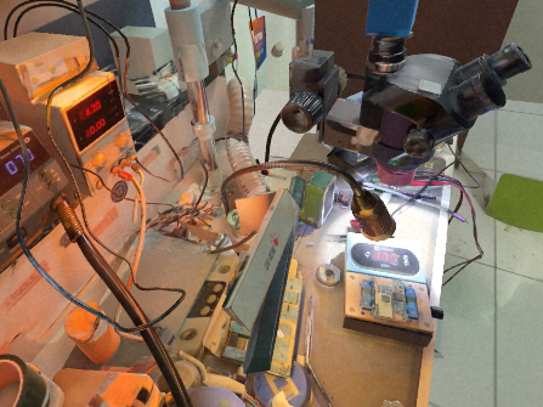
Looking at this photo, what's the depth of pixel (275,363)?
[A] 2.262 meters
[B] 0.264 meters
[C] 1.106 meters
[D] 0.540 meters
D
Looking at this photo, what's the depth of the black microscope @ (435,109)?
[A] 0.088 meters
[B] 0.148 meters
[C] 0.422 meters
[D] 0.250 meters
C
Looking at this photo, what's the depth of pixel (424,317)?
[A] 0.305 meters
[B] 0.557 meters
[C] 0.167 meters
B
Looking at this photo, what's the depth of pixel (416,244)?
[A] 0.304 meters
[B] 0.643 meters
B
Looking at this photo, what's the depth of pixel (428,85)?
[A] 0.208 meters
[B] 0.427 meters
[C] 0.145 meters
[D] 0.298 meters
B
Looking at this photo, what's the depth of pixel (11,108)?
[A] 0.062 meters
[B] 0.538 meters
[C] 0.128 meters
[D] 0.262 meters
D
